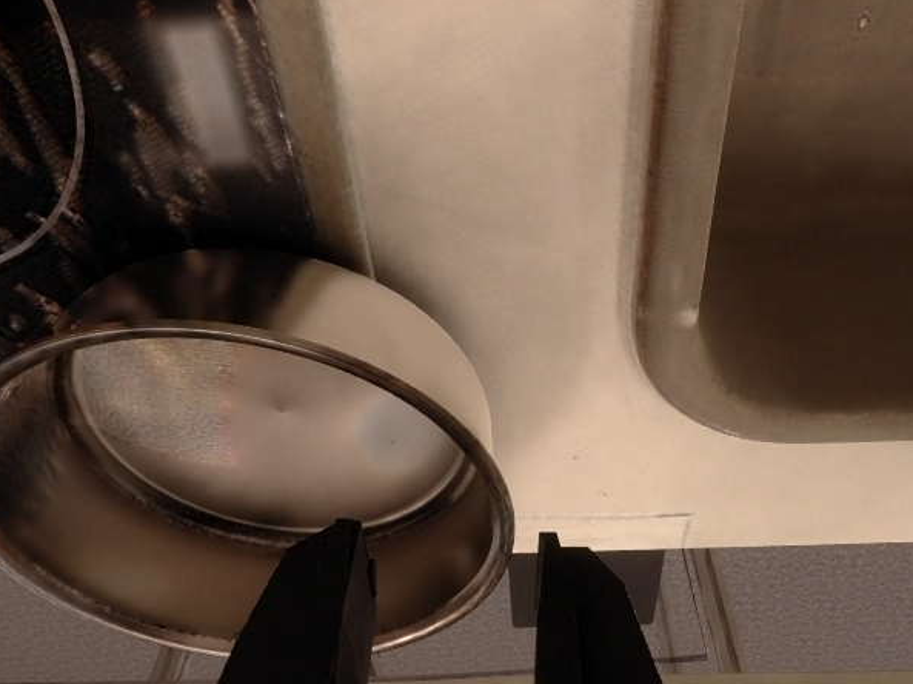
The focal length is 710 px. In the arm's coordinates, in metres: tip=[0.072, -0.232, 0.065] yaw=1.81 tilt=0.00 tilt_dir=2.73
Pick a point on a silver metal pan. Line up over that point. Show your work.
Silver metal pan: pixel (247, 387)
Where the gripper would land: (463, 377)
Offset right in the image ≈ -0.045 m
Offset up in the image ≈ -0.004 m
Image right, in the arm's axes = (cos(yaw), sin(yaw)) = (cos(1.81), sin(1.81)) = (-0.237, 0.972)
Image up, in the arm's axes = (-sin(yaw), cos(yaw)) = (-0.972, -0.237)
Move = offset right × image right + offset up × image up = -0.045 × (-0.237, 0.972) + (-0.004) × (-0.972, -0.237) = (0.015, -0.043) m
Target = tip + move = (0.072, -0.232) + (0.015, -0.043) = (0.087, -0.275) m
Length of the move = √(0.015² + (-0.043)²) = 0.046 m
Lined up before moving (within 0.02 m)? 0.046 ≥ 0.02, so no
